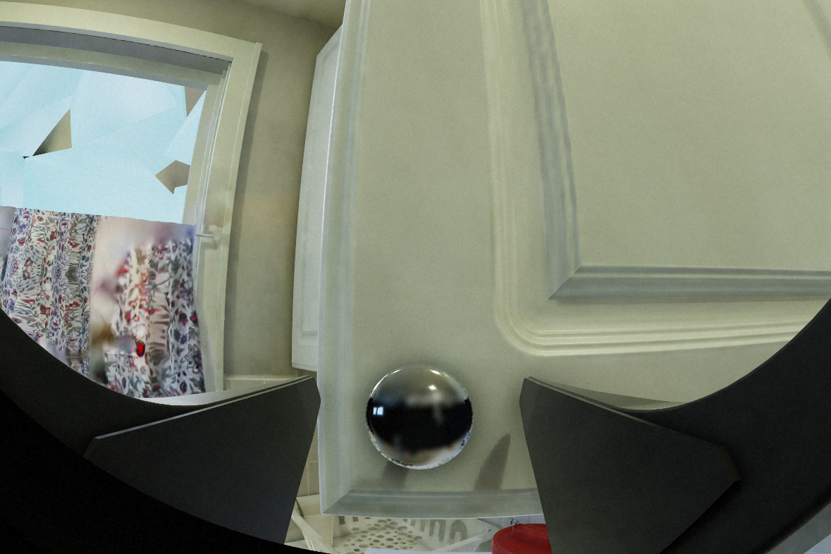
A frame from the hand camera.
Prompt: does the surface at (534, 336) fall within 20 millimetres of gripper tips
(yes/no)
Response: No.

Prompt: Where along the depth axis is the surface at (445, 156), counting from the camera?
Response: 148 millimetres.

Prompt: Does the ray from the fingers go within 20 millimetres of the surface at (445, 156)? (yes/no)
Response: No.

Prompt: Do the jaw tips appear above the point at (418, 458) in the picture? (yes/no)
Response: Yes.

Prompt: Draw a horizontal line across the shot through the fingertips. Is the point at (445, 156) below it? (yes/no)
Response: No.

